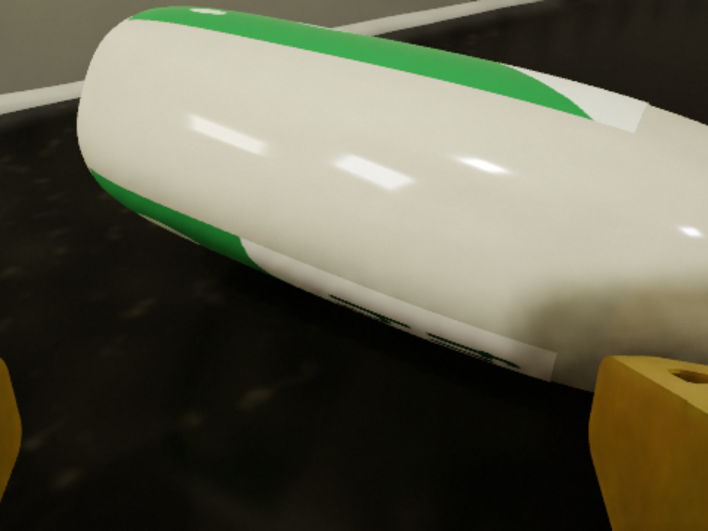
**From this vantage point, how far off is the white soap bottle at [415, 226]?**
3.8 inches

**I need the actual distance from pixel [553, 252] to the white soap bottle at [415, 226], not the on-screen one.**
0.7 inches

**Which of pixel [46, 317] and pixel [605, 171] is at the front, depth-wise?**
pixel [605, 171]

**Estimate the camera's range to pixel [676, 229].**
3.5 inches

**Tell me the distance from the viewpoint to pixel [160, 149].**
4.5 inches

